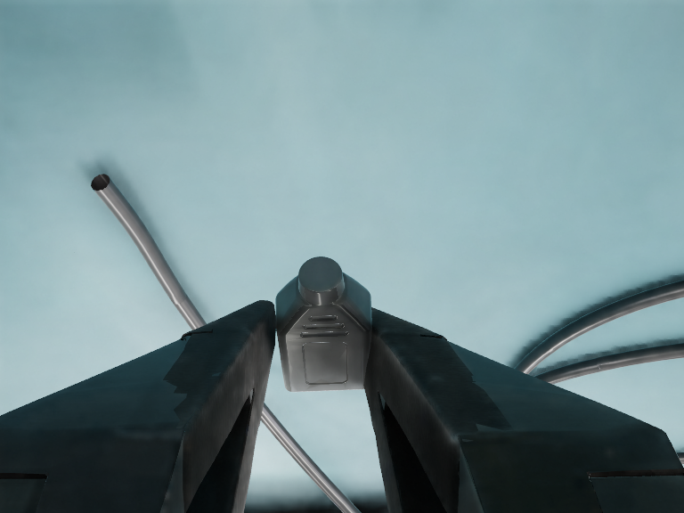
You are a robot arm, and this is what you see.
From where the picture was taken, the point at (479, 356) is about 12.9 centimetres away.
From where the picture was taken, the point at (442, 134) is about 19.8 centimetres away.
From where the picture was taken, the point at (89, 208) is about 22.2 centimetres away.
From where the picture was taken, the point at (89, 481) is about 8.6 centimetres away.
